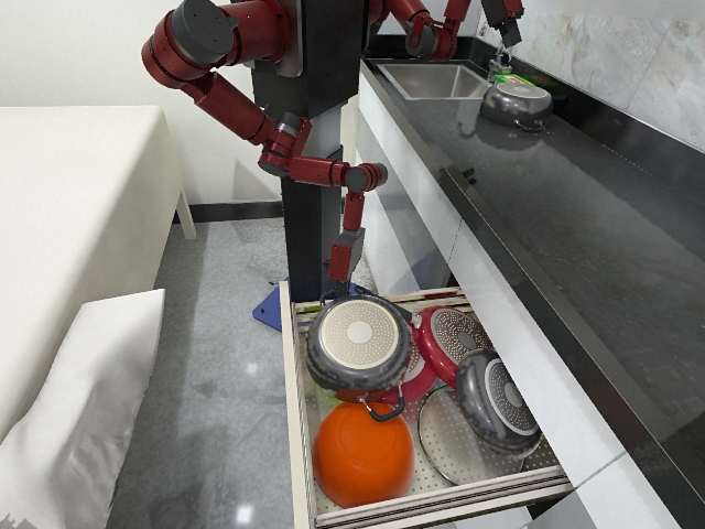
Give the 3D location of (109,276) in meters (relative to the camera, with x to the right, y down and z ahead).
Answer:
(-0.661, 0.031, 0.999)

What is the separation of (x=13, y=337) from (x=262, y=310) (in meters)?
0.98

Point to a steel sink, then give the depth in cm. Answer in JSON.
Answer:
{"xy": [468, 86], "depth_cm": 167.7}

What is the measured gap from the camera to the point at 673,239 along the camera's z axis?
2.534 ft

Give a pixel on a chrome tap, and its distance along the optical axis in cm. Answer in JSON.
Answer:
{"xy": [496, 69], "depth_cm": 151.5}

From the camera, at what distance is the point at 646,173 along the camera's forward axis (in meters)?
1.00

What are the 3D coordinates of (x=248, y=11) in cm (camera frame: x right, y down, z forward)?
(-21.4, -51.9, 75.3)

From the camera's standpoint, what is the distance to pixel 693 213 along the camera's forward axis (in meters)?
0.86

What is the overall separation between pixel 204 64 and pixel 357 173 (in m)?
0.35

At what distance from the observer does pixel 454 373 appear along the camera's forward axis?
0.81 meters

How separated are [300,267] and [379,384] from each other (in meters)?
0.82

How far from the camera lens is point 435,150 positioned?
99.8 cm

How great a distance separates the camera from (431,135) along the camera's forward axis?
1.12m

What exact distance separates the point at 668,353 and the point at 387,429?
478 mm

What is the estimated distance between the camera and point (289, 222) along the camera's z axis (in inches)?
52.94

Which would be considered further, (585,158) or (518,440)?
(585,158)

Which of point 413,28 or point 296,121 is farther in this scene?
point 413,28

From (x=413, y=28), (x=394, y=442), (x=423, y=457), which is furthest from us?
(x=413, y=28)

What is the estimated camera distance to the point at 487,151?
1049 mm
